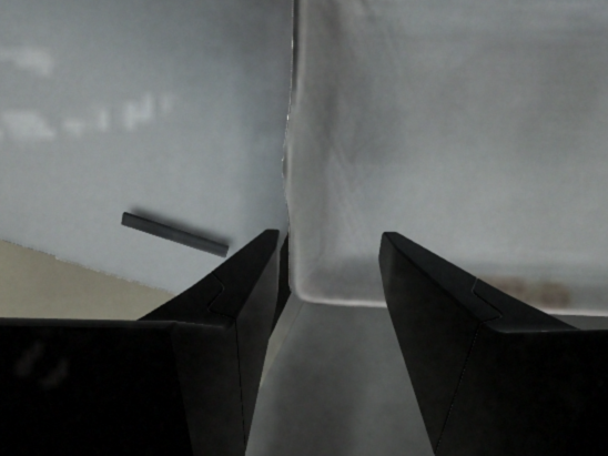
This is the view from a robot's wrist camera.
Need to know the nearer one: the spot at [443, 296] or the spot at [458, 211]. The spot at [443, 296] is closest.
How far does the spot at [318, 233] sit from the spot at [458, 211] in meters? Just about 0.061m.
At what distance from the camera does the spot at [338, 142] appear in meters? Maybe 0.141m.
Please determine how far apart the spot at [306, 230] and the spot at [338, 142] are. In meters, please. Approximately 0.038m.
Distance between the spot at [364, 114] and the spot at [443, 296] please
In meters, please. It comes to 0.086m.
